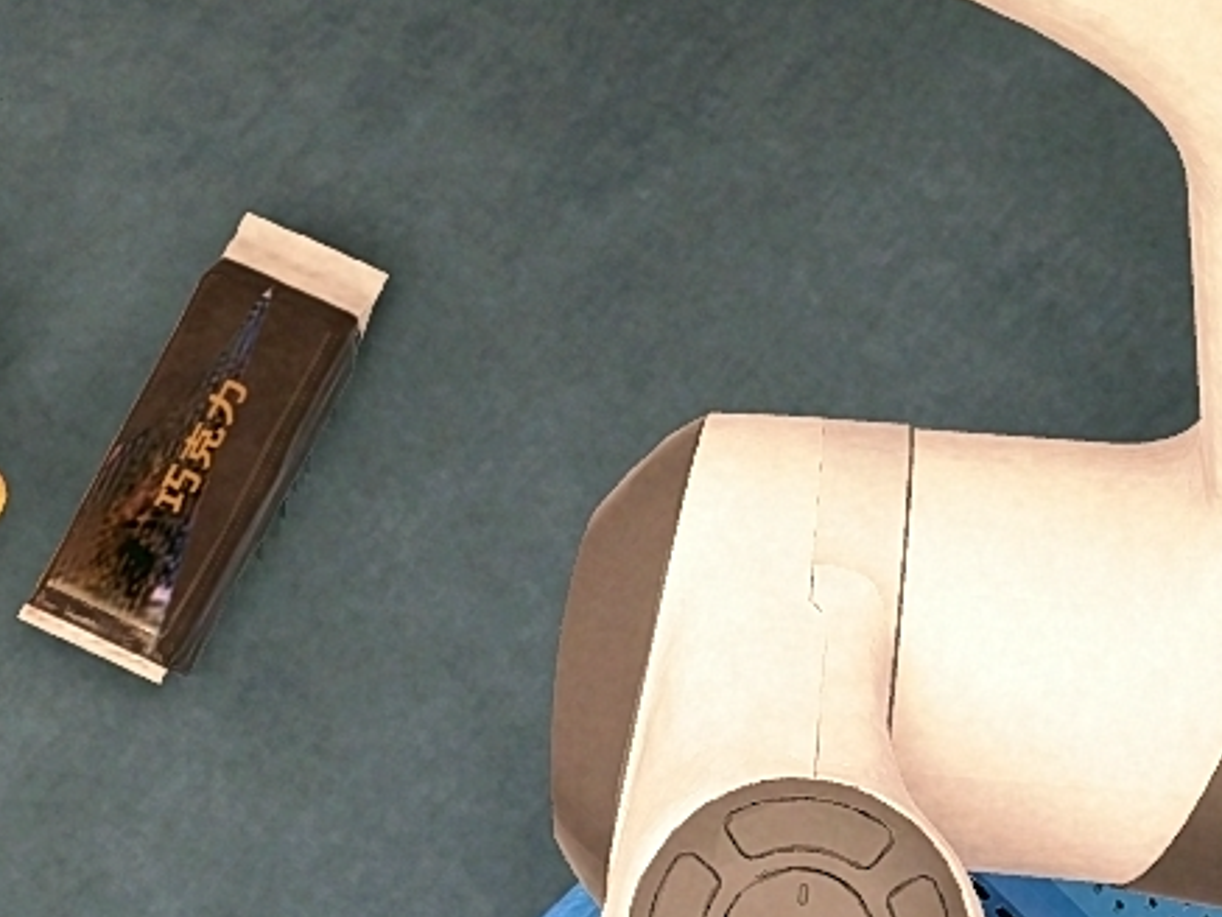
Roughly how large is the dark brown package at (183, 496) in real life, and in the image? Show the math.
True size ≈ 14.2 cm
Edge pixels: (99, 654), (320, 243)
Size in the image = √((320 - 99)² + (654 - 243)²) = 467 px
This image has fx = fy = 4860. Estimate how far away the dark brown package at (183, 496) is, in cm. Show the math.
Distance from the camera = focal length · true size / size in the image = 4860 · 14.2 / 467 = 147.8 cm
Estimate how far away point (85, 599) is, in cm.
137.3
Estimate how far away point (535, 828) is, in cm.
137.9
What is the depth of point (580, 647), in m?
1.041
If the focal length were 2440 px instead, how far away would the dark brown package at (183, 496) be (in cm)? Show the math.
Distance from the camera = focal length · true size / size in the image = 2440 · 14.2 / 467 = 74.2 cm
